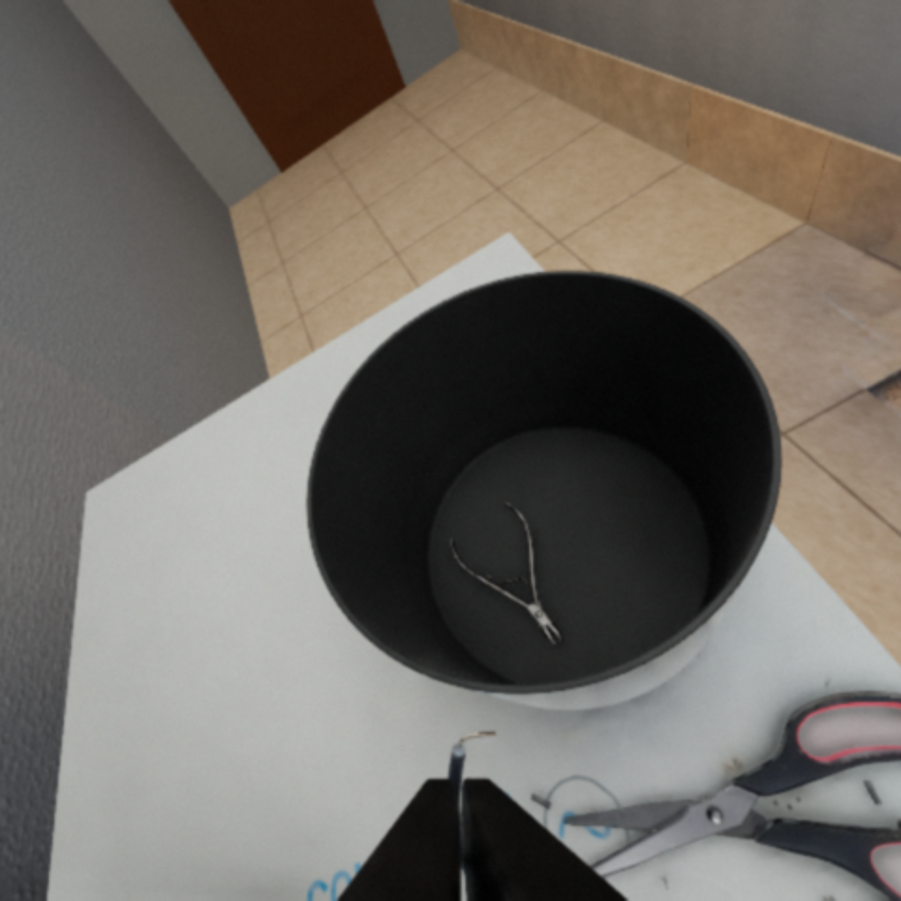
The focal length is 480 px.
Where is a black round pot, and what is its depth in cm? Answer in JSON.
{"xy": [629, 573], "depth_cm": 30.6}
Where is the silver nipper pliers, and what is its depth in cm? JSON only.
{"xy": [541, 620], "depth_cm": 30.8}
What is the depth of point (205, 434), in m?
0.547
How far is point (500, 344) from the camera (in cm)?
30.6
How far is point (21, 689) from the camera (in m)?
0.497
